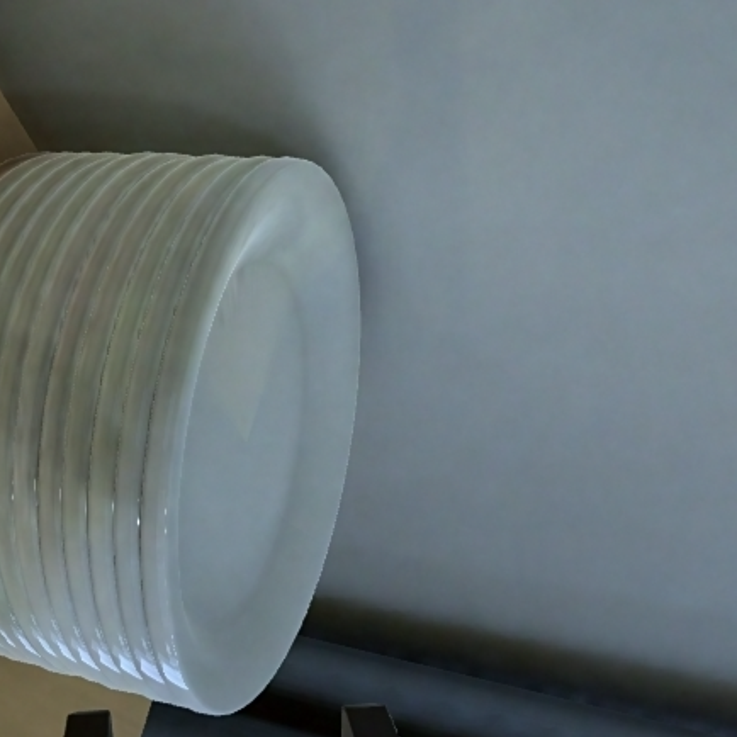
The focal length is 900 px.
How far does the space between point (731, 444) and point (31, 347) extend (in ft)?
1.150

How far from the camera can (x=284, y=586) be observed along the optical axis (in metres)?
0.381

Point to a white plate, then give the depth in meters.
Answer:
(248, 469), 0.343 meters

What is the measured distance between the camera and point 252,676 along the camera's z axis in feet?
1.092

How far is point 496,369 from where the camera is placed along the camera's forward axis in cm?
45.9

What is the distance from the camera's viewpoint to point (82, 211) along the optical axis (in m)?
0.276

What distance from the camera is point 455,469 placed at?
0.565 metres

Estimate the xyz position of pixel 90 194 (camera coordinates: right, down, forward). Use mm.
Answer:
(-87, -53, 282)

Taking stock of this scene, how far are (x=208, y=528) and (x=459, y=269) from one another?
15.8 centimetres

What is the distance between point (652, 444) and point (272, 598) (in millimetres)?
221

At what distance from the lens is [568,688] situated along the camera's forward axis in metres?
0.973

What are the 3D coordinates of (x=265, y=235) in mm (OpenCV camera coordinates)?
(-36, -43, 315)

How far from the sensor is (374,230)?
15.24 inches

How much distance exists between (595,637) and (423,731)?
177mm

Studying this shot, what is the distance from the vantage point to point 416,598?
0.818m
